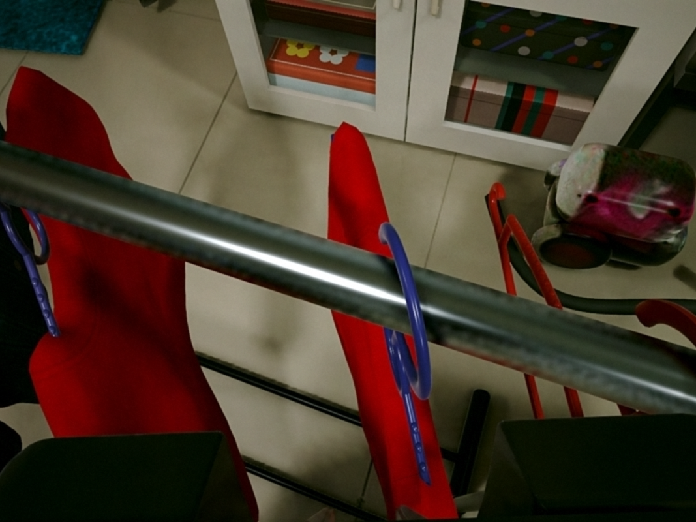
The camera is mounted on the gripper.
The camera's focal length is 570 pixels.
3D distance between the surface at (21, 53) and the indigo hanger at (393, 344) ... 1680 mm
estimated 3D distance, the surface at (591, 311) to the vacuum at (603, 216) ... 224 mm
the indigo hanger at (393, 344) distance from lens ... 247 mm
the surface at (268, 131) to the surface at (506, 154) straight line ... 563 mm
